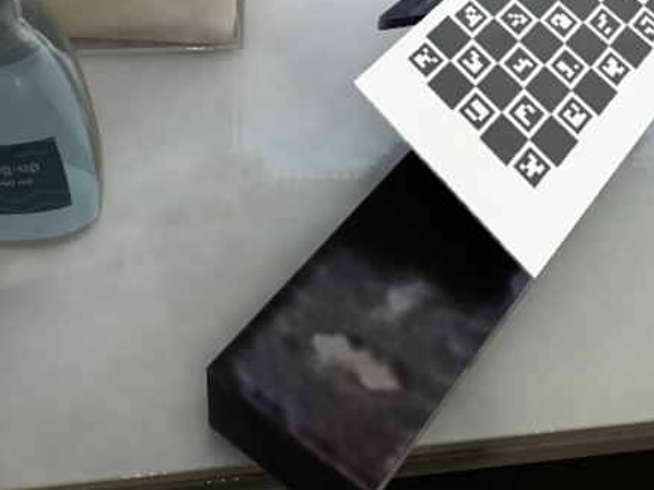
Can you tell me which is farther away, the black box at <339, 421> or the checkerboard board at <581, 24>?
The checkerboard board
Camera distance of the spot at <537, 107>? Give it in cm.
40.1 cm
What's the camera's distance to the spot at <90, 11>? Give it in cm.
48.5 cm
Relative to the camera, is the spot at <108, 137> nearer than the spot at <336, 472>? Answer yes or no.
No
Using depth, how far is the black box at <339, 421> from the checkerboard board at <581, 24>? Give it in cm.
25.9 cm
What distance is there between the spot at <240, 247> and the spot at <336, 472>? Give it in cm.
16.1 cm
